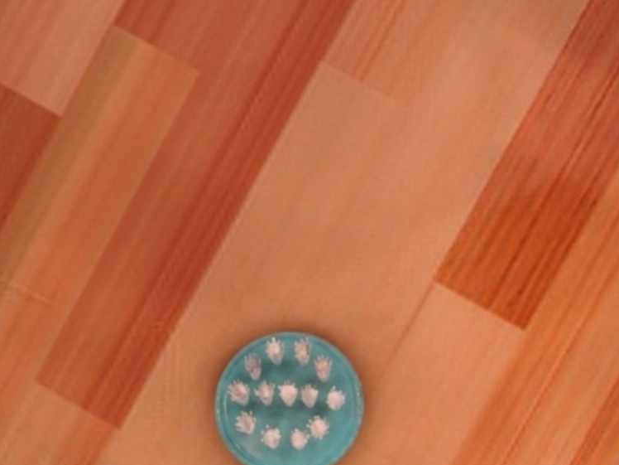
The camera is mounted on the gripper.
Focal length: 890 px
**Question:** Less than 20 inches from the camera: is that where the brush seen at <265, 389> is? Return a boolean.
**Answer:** true

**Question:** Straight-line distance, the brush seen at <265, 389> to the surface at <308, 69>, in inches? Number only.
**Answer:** 3.6

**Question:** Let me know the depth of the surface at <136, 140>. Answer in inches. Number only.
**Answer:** 10.3

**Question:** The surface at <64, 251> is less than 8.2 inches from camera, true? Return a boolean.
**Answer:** false

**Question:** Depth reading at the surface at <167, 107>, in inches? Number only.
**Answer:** 10.2

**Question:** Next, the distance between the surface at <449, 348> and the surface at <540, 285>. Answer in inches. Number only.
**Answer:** 1.2

